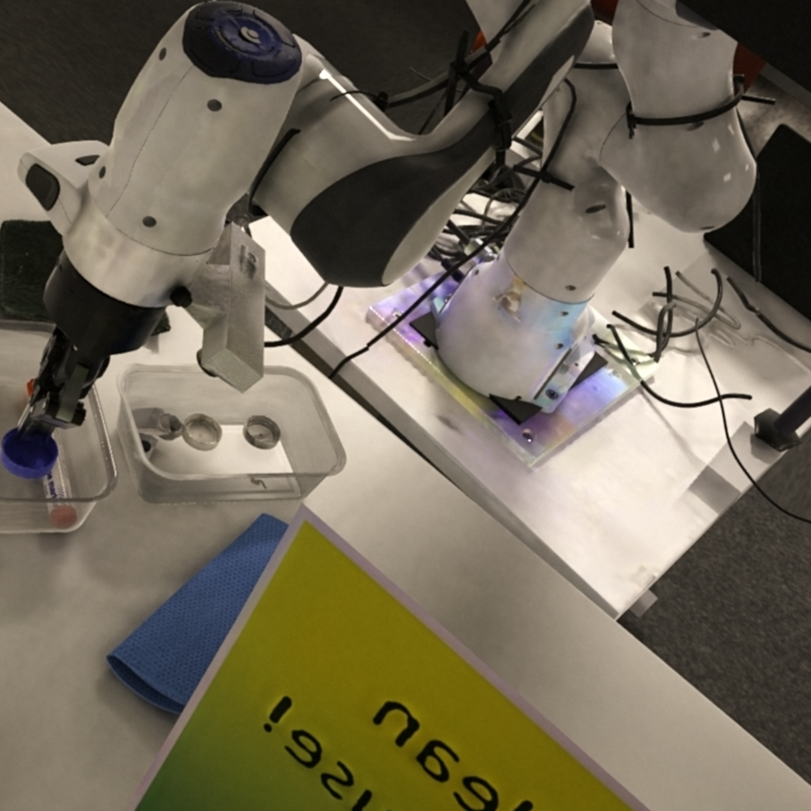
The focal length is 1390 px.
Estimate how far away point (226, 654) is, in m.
0.55
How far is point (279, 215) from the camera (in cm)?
85.8
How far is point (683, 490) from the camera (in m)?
1.57
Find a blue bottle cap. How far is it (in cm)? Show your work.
Position in the image: (12, 451)
Edges: (1, 446), (55, 462)
Apparent size = √((55 - 1)² + (462 - 446)²) = 56 px
Physical size ≈ 3.8 cm
Depth = focal length · physical size / apparent size = 1390 · 3.8 / 56 = 94.3 cm
